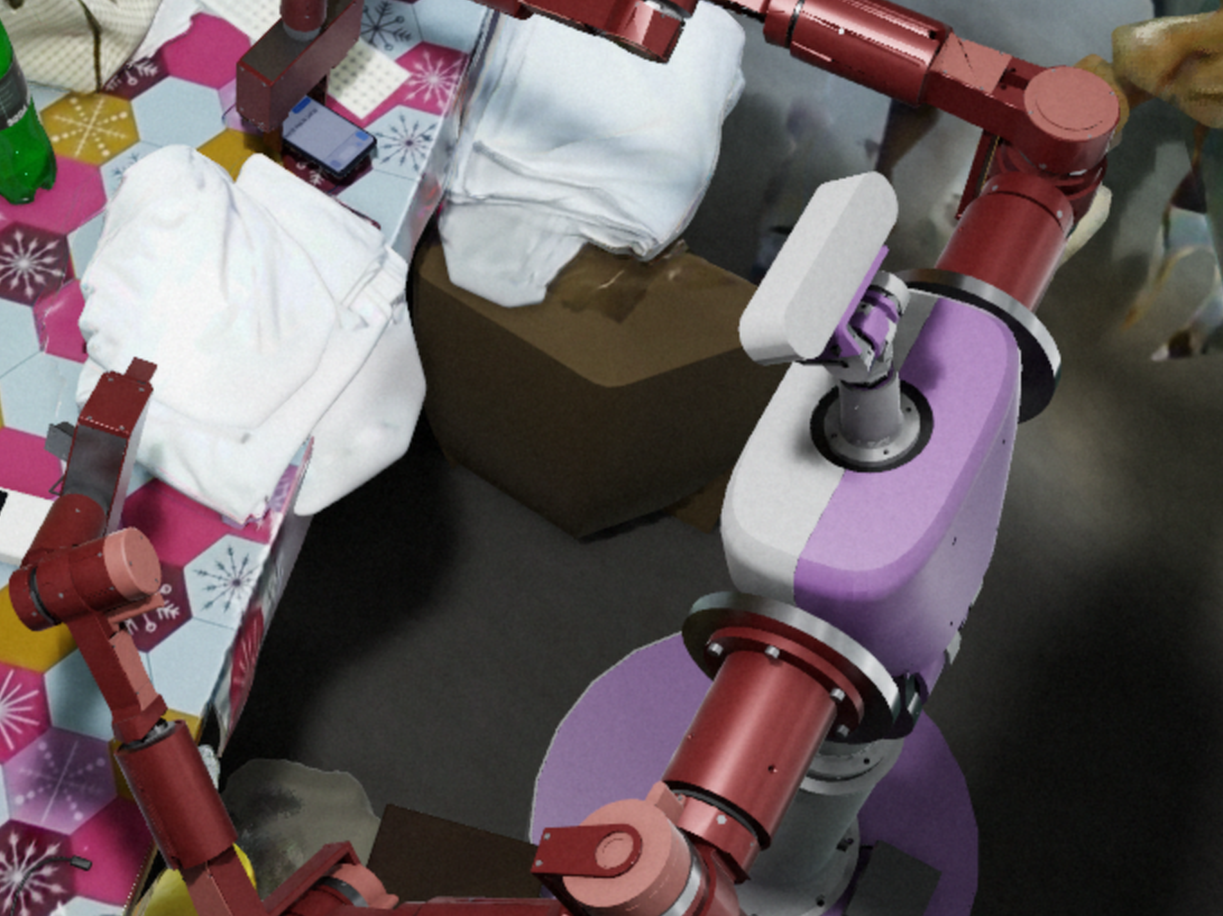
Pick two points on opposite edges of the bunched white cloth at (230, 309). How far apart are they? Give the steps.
Physical span ≈ 26.3 cm
Edge pixels: (101, 229), (319, 365)
Apparent span = sqrt((319 - 101)^2 + (365 - 229)^2) = 257 px
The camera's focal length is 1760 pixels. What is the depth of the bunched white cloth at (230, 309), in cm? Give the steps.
Depth = focal length * physical span / apparent span = 1760 * 26.3 / 257 = 180.1 cm
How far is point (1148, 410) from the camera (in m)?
2.837
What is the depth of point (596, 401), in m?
2.154
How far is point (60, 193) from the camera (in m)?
1.931
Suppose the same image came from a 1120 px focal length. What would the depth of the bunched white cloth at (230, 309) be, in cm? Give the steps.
Depth = focal length * physical span / apparent span = 1120 * 26.3 / 257 = 114.6 cm
